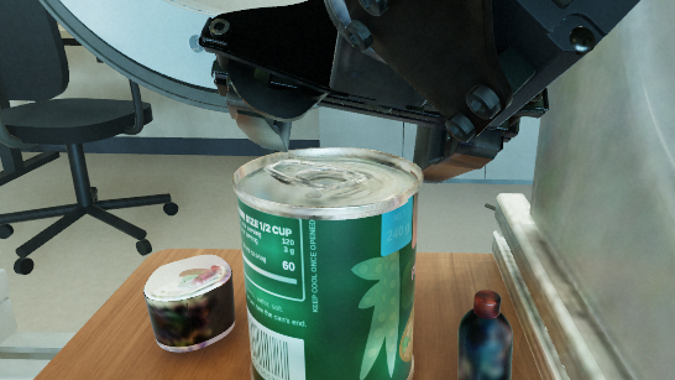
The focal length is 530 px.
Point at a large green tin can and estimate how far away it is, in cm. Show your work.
Location: (339, 297)
Opposite edges: (245, 285), (415, 285)
Span in the image = 415 − 245 = 170 px
True span ≈ 6.0 cm
Distance = focal length × true span ÷ span in the image = 530 × 6.0 ÷ 170 = 18.7 cm
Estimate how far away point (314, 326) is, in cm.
17.7
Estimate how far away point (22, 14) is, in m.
1.49
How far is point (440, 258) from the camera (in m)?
0.31
